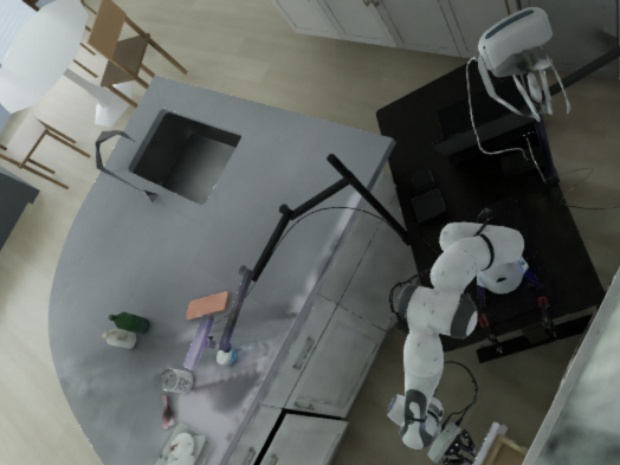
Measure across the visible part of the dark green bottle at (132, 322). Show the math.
Physical size ~ 19.1 cm
Edges: (109, 316), (149, 327)
Size in pixels = sqrt((149 - 109)**2 + (327 - 316)**2) = 41 px
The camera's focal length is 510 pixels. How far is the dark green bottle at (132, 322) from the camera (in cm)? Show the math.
Distance from the camera = focal length * physical size / size in pixels = 510 * 19.1 / 41 = 237.6 cm
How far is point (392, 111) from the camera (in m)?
2.353
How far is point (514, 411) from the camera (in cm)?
242.7
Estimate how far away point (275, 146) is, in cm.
234.4
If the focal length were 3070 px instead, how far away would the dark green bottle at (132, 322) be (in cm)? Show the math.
Distance from the camera = focal length * physical size / size in pixels = 3070 * 19.1 / 41 = 1430.2 cm
